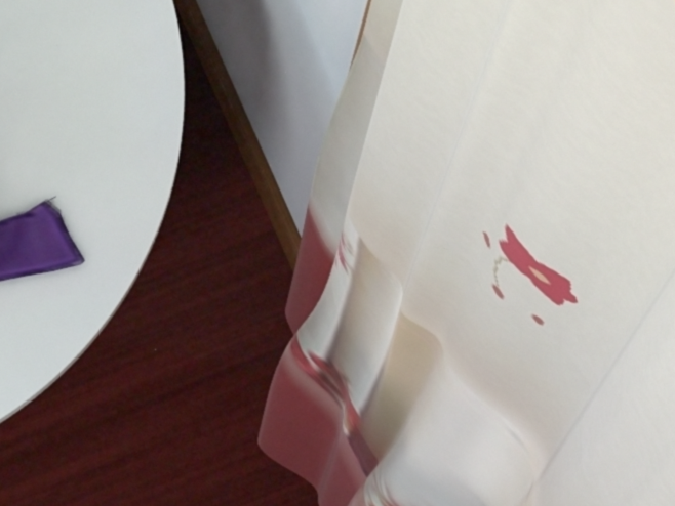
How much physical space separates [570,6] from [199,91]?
211.4 cm

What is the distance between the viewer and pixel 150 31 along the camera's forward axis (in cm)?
347.1

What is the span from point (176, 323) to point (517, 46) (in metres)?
1.938

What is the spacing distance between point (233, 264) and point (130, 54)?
0.757 meters

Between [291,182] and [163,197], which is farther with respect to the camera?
[291,182]

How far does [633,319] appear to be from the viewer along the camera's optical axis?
2.467 metres

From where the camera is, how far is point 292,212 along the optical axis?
13.444 feet

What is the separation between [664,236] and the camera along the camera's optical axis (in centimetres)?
230.2

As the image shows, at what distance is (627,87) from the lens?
2142 millimetres

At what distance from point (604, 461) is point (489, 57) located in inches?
15.35

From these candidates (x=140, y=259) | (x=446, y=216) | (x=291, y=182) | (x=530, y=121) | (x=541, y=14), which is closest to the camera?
(x=541, y=14)

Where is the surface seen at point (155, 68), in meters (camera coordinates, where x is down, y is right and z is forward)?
(-0.183, -0.180, 3.461)

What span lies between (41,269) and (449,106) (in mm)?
951

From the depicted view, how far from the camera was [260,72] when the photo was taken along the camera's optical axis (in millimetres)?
3943

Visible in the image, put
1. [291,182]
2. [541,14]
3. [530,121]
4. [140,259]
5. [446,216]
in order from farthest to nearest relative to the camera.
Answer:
[291,182] → [140,259] → [446,216] → [530,121] → [541,14]

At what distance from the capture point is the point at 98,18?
3.470 meters

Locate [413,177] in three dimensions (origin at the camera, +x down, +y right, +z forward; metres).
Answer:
(-0.059, 0.060, 2.729)

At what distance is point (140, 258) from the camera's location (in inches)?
134.27

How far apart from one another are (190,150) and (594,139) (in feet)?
6.529

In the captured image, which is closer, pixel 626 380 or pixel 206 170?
pixel 626 380

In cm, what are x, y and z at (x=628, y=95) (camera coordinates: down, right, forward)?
(-9.7, 17.9, 215.2)

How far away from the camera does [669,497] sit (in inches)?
96.17

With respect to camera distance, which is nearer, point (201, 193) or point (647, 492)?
point (647, 492)
